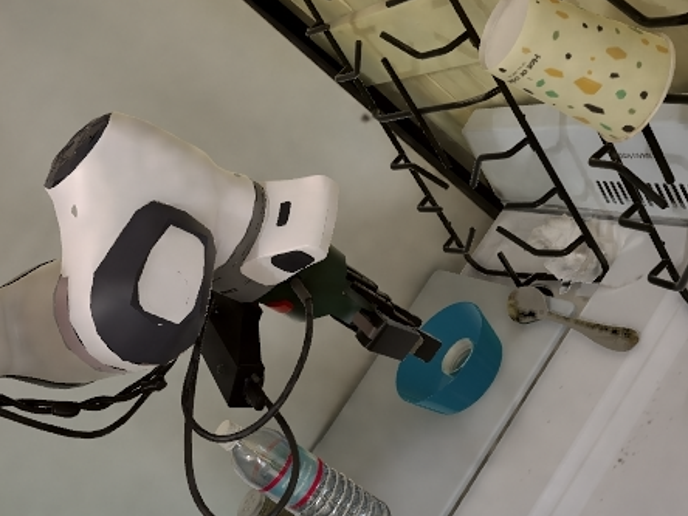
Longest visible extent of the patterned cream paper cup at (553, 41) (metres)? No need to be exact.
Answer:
The physical length of the patterned cream paper cup at (553, 41) comes to roughly 0.13 metres.
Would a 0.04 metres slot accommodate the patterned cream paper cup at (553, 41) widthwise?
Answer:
no
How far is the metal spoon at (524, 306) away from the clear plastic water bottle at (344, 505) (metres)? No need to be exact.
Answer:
The distance of the metal spoon at (524, 306) from the clear plastic water bottle at (344, 505) is about 0.27 metres.
